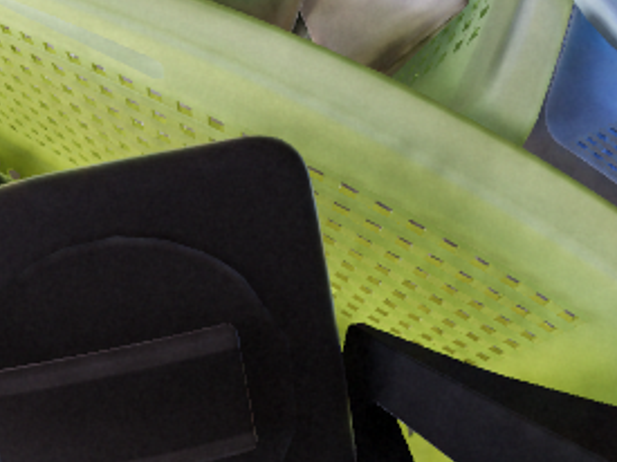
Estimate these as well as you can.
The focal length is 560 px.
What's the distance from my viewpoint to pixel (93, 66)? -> It's about 140 mm away.
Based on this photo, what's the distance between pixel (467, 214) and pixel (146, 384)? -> It comes to 79 mm.
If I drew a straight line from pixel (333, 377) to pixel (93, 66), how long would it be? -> My estimate is 110 mm.
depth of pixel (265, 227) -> That's 77 mm.
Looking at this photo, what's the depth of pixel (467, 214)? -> Roughly 119 mm from the viewpoint.
